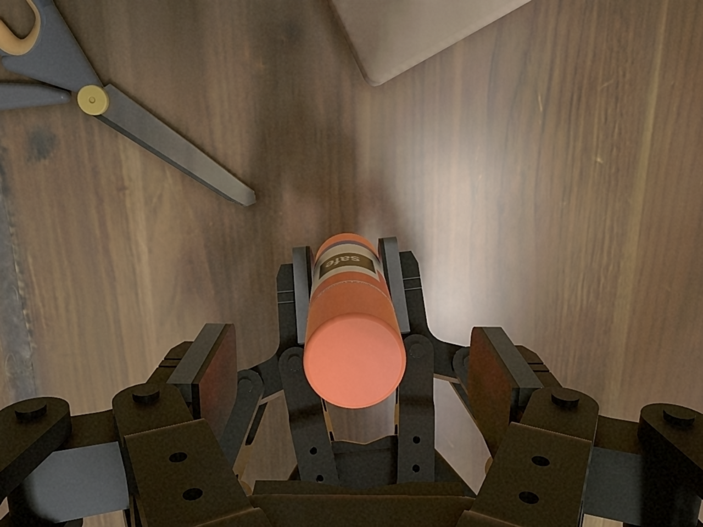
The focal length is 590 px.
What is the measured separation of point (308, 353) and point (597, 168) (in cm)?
24.5

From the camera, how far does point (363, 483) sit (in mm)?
198

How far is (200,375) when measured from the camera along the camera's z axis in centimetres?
12.1

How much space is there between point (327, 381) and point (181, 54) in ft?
0.74

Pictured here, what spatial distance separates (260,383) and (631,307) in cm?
24.5

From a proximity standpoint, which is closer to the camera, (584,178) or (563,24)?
(563,24)

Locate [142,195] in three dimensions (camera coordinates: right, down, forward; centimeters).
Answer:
(-11.6, -3.8, 32.7)

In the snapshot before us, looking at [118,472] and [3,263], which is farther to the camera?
[3,263]

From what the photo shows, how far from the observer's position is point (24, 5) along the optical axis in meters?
0.30

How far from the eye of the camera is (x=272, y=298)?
344 mm

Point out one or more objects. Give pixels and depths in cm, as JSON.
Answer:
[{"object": "orange glue stick", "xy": [350, 252], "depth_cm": 21.3}]

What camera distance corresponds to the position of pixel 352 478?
0.651 ft

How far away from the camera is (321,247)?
24.4 centimetres

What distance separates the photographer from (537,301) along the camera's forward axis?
0.35 meters

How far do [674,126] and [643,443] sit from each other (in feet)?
0.90

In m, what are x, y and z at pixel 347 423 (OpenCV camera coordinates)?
(-0.002, 0.099, 0.365)

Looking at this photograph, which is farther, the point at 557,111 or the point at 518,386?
the point at 557,111

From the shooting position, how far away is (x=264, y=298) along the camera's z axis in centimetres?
34.4
